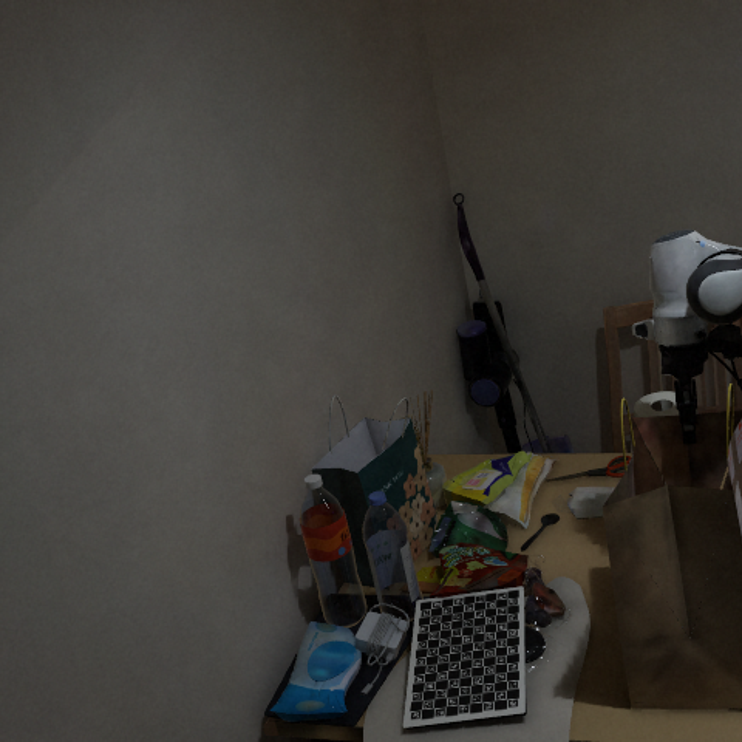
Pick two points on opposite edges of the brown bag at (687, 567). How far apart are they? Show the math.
Physical span ≈ 47.6 cm
Edge pixels: (671, 416), (702, 709)
Apparent span = √((702 − 671)² + (709 − 416)²) = 295 px
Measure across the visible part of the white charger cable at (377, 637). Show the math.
Physical span ≈ 8.3 cm
Edge pixels: (358, 629), (400, 648)
Apparent span = √((400 − 358)² + (648 − 629)²) = 46 px
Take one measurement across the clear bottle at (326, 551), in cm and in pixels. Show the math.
Physical span ≈ 8.0 cm
Edge pixels: (308, 556), (352, 545)
Apparent span = √((352 − 308)² + (556 − 545)²) = 45 px
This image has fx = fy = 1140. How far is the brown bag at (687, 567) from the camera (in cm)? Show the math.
Distance = focal length × physical span / apparent span = 1140 × 47.6 / 295 = 183.9 cm
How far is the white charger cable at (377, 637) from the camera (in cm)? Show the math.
Distance = focal length × physical span / apparent span = 1140 × 8.3 / 46 = 205.7 cm
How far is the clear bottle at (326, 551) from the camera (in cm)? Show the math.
Distance = focal length × physical span / apparent span = 1140 × 8.0 / 45 = 202.7 cm
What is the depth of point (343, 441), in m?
2.257
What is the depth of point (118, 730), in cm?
156.5
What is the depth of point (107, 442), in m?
1.558
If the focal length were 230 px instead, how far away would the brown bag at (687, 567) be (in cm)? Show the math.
Distance = focal length × physical span / apparent span = 230 × 47.6 / 295 = 37.1 cm
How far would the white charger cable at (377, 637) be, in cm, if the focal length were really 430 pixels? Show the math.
Distance = focal length × physical span / apparent span = 430 × 8.3 / 46 = 77.6 cm
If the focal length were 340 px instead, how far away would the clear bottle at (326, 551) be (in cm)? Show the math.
Distance = focal length × physical span / apparent span = 340 × 8.0 / 45 = 60.4 cm
